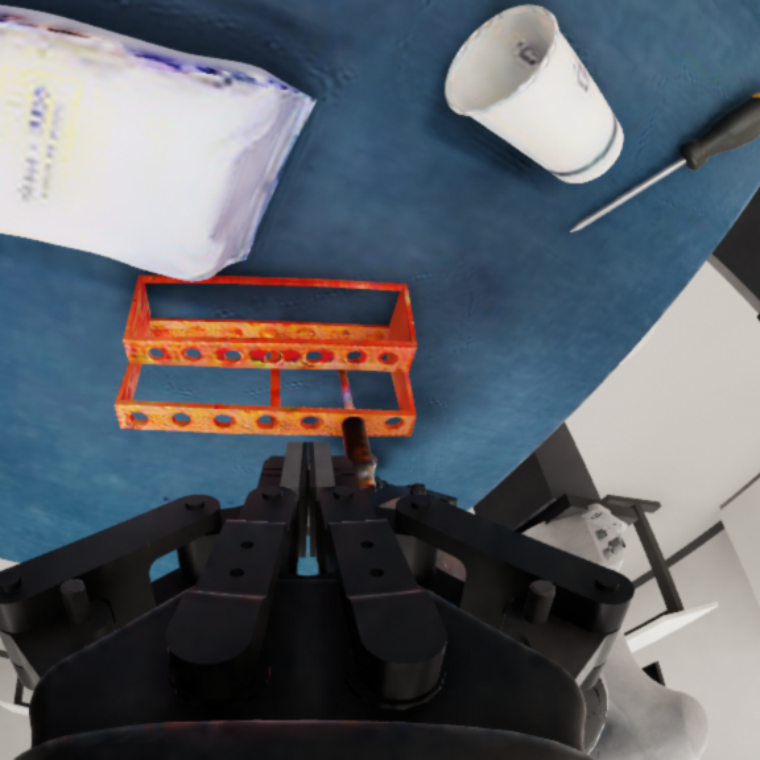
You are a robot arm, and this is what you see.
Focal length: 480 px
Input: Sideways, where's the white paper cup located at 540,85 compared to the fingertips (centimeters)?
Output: right 10.2 centimeters
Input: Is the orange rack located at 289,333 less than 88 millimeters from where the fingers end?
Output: no
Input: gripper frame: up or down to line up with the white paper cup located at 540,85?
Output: up
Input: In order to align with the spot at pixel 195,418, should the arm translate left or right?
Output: left
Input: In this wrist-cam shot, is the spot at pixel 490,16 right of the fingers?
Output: yes
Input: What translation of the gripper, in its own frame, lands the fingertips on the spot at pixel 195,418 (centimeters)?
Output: left 6.6 centimeters, then down 2.0 centimeters, then forward 12.1 centimeters
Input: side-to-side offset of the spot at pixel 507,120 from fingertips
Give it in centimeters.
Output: right 9.3 centimeters
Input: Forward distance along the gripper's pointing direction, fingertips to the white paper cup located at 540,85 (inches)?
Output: 2.0 inches
